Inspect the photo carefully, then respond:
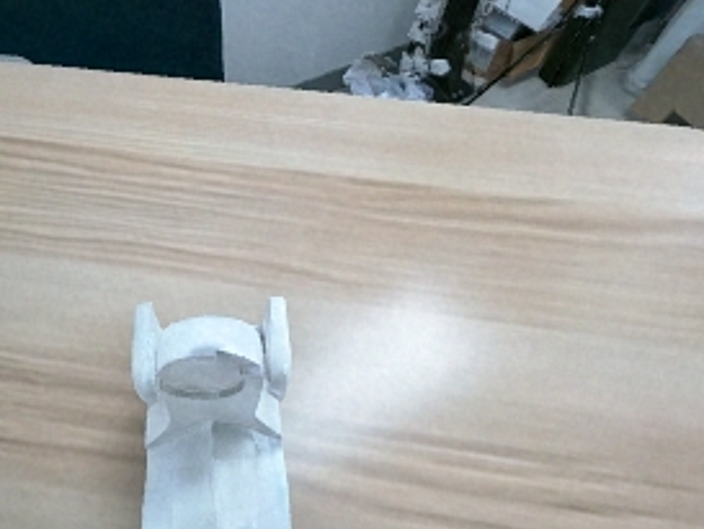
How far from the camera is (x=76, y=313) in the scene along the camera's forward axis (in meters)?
0.171

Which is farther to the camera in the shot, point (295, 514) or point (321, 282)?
point (321, 282)

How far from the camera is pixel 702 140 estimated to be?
0.323 m

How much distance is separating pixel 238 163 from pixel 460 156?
0.400ft

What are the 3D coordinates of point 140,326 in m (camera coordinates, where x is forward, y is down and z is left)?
(0.118, 0.018, 0.061)

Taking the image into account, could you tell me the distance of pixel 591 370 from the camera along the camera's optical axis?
0.209m

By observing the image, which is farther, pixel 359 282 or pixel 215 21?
pixel 215 21

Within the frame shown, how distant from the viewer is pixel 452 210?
25.2 centimetres

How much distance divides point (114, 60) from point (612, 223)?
1.206 ft

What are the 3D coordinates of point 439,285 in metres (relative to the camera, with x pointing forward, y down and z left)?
(0.221, 0.011, -0.035)

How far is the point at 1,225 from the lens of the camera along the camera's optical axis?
0.620ft

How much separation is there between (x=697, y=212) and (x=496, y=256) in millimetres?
112

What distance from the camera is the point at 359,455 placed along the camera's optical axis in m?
0.164

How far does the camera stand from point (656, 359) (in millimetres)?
219

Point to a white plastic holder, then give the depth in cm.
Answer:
(207,450), 10.1 cm

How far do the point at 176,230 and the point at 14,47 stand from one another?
297 millimetres

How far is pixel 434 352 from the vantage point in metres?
0.198

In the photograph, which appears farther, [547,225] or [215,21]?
[215,21]
